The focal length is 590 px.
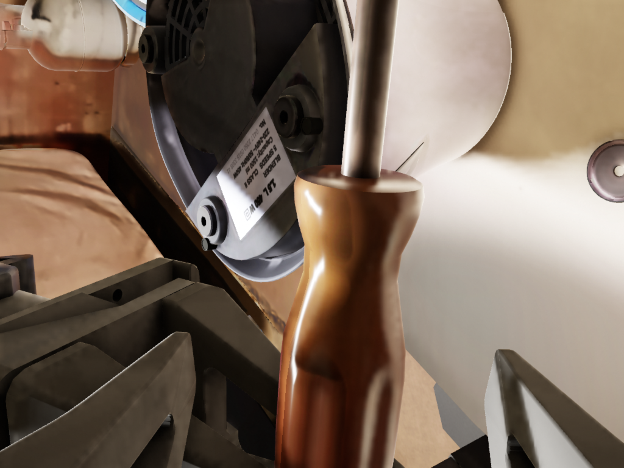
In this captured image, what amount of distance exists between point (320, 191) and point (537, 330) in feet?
0.891

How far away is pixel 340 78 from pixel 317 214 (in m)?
0.124

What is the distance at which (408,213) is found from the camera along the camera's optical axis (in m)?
0.106

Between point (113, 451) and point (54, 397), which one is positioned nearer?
point (113, 451)

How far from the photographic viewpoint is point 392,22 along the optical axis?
0.103 metres

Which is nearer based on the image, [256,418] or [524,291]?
[524,291]

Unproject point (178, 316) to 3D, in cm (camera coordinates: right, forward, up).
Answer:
(-3.6, 16.1, -2.3)

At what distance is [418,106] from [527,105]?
93 mm

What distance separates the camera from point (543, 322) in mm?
331

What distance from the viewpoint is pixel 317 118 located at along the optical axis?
8.46 inches

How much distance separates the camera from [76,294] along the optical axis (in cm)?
16.8

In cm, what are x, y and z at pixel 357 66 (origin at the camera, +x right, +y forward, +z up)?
(0.8, 10.5, 3.0)

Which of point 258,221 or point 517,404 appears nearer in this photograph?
point 517,404

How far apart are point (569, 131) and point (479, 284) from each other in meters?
0.107

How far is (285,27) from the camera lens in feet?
0.807

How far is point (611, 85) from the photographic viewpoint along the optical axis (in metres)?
0.284

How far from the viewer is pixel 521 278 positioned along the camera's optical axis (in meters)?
0.339
